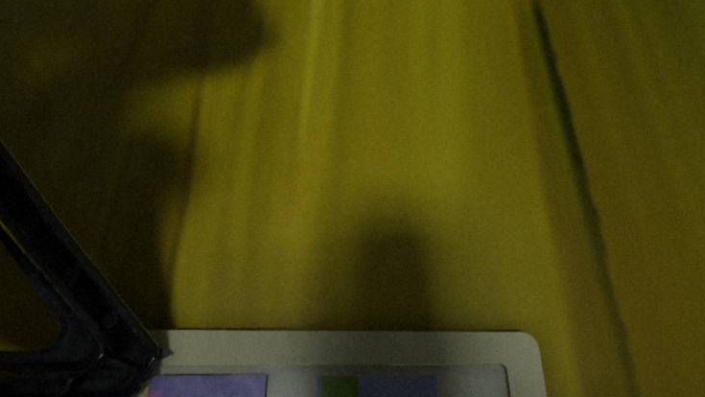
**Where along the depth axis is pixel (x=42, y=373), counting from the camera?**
8.5 cm

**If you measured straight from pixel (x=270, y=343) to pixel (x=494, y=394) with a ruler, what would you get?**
5.8 cm

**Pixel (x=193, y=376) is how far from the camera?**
10.6 cm

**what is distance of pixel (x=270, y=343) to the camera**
10.9 cm

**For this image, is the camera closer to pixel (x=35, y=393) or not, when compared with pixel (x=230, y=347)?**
yes

